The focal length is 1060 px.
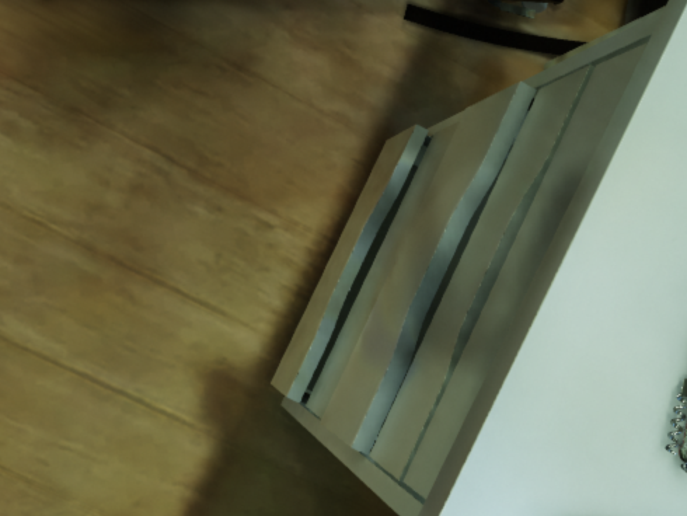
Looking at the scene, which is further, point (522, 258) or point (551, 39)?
point (551, 39)

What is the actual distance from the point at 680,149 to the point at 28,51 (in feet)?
2.839

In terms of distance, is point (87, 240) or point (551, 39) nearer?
point (87, 240)

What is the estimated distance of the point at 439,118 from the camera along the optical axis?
4.370ft

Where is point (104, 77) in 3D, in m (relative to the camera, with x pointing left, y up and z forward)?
(0.277, 0.209, 1.258)

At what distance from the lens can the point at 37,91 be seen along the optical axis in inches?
48.96

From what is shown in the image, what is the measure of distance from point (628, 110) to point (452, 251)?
28.1cm

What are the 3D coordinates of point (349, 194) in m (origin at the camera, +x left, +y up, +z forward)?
(-0.008, 0.078, 1.310)

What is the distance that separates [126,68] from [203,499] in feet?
1.704

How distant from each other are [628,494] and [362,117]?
798 mm

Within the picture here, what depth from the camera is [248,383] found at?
1284mm

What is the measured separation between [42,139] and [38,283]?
166 millimetres

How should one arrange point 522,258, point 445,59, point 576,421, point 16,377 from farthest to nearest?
point 445,59 > point 16,377 > point 522,258 > point 576,421

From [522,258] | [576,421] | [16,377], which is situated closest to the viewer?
[576,421]

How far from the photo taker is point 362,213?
3.929 ft

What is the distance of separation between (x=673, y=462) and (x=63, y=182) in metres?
0.854

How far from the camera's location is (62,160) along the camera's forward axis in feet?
4.093

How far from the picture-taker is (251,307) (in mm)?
1286

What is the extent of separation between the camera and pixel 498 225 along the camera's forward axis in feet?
2.565

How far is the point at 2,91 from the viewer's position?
123.6cm

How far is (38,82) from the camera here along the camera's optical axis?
124.4 centimetres

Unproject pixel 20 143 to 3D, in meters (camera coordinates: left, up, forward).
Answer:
(0.370, 0.130, 1.239)
